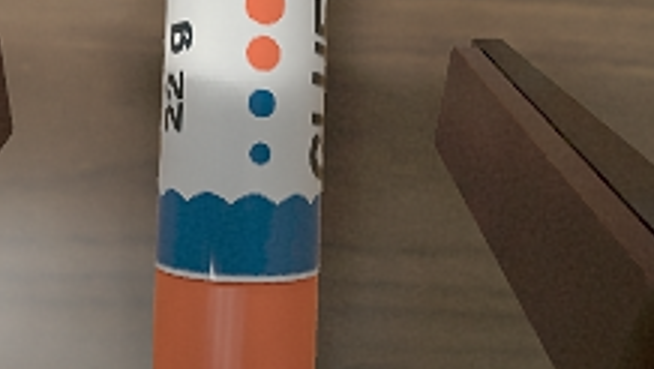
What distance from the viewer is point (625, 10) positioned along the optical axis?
129 millimetres

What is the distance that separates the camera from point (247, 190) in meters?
0.092

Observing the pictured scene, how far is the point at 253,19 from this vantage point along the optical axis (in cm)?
9.1

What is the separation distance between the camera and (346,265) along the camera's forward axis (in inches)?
4.86

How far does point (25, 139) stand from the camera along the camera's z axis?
4.47 inches

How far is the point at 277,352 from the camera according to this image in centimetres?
9.6

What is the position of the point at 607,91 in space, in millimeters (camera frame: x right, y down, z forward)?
(52, -19, 129)

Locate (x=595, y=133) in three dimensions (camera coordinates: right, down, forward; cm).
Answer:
(2.5, -0.5, 6.4)

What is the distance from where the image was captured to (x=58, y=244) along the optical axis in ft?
0.379

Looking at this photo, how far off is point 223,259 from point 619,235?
0.185ft

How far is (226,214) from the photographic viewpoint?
9.2 centimetres

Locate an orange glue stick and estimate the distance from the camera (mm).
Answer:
[256,340], 94 mm
